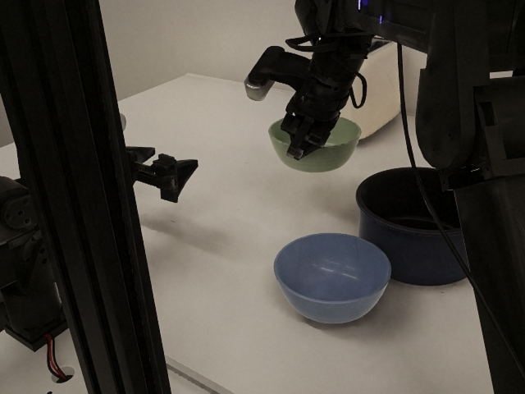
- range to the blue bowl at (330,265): 69.5 cm
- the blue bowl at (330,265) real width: 13.1 cm
